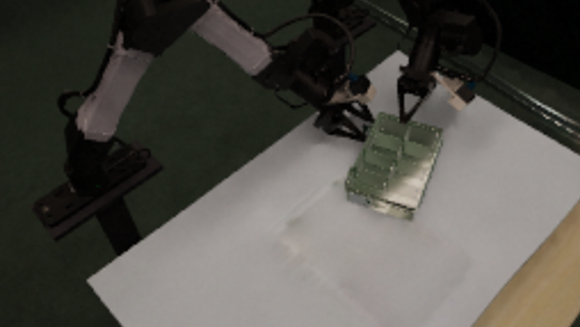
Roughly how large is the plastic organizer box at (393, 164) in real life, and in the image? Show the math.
Real size ~ 13.7 cm
Endpoints: (358, 154), (431, 176)
Apparent size = sqrt((431 - 358)**2 + (176 - 154)**2) = 76 px
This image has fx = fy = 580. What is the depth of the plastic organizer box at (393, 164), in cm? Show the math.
Depth = focal length * real size / apparent size = 580 * 13.7 / 76 = 104.6 cm
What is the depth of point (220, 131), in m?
2.036
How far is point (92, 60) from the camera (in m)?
2.337
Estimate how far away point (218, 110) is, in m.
2.110
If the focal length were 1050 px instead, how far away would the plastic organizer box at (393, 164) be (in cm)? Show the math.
Depth = focal length * real size / apparent size = 1050 * 13.7 / 76 = 189.3 cm
